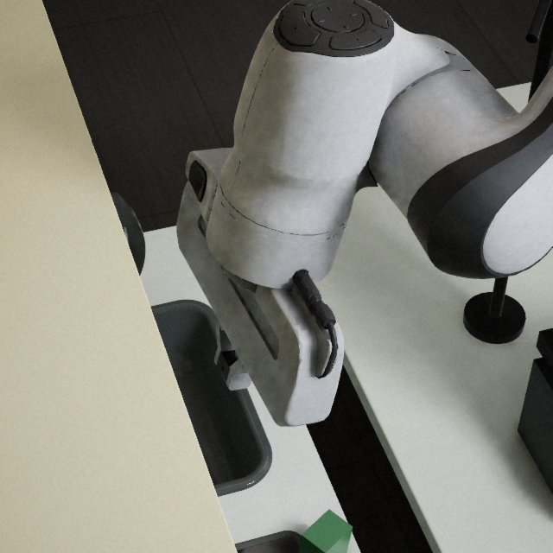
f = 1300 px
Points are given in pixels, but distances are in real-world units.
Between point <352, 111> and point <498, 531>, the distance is 65 cm.
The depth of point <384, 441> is 137 cm.
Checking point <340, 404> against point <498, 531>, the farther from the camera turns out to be point <340, 404>.
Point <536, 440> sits 132 cm from the camera.
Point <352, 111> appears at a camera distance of 76 cm.
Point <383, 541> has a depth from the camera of 178 cm.
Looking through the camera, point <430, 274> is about 153 cm away.
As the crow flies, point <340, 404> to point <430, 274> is 47 cm.
